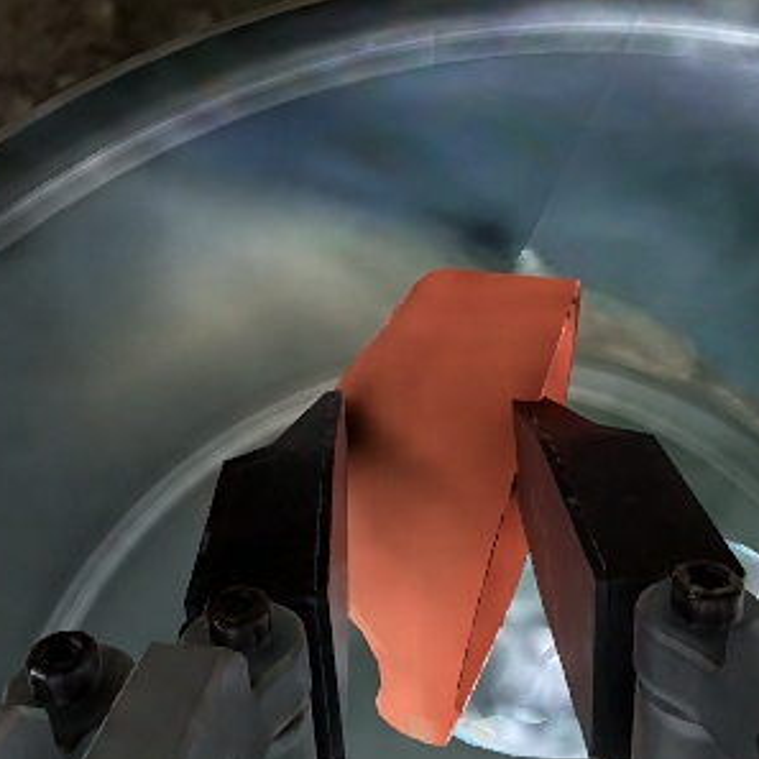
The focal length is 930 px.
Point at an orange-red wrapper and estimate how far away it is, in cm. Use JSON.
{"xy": [443, 463], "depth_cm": 12.5}
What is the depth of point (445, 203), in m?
0.219
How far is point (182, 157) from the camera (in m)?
0.172
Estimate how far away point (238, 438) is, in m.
0.279
